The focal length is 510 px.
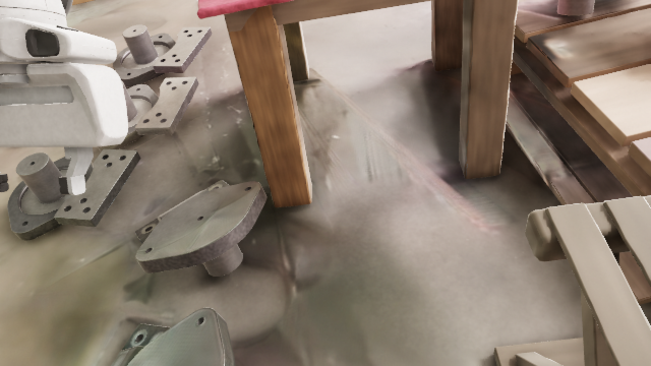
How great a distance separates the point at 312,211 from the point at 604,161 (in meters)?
0.377

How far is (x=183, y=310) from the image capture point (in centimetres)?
64.3

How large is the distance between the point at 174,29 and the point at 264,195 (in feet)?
2.283

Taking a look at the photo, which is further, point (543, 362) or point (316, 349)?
point (316, 349)

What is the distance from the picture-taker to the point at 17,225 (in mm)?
767

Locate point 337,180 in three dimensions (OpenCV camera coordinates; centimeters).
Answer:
(1.7, -0.4, 76.4)

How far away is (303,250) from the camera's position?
2.235ft

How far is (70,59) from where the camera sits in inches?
17.36

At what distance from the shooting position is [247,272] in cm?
66.9

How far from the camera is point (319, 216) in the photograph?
2.361ft

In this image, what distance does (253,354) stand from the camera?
58.7cm

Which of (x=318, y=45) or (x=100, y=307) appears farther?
(x=318, y=45)

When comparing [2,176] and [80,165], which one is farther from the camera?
[2,176]

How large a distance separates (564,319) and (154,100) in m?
0.763

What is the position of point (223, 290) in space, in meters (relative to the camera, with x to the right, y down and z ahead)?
(-0.131, 0.137, 0.655)

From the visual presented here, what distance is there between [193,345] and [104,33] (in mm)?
969

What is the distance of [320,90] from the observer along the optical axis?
3.051 feet
